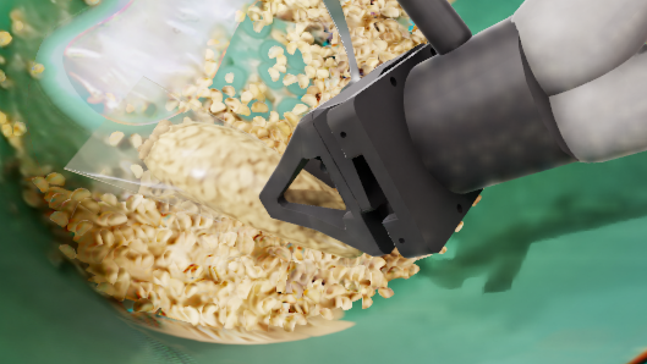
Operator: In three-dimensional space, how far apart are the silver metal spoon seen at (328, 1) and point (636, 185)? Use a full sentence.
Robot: Measured point to point, the silver metal spoon seen at (328, 1) and point (636, 185) are 24.4 cm apart.
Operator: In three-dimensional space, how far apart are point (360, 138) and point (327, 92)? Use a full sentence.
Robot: Measured point to point, point (360, 138) and point (327, 92) are 18.7 cm apart.
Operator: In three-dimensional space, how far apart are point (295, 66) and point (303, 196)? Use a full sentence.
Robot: Measured point to point, point (295, 66) and point (303, 196) are 13.2 cm apart.
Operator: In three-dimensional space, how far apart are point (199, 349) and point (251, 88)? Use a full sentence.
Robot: Measured point to point, point (199, 349) and point (251, 88) are 18.2 cm apart.
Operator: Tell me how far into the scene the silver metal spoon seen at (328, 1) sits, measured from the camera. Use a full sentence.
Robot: From where the picture was taken, the silver metal spoon seen at (328, 1) is about 39.7 cm away.
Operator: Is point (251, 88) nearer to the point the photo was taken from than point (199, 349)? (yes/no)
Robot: No
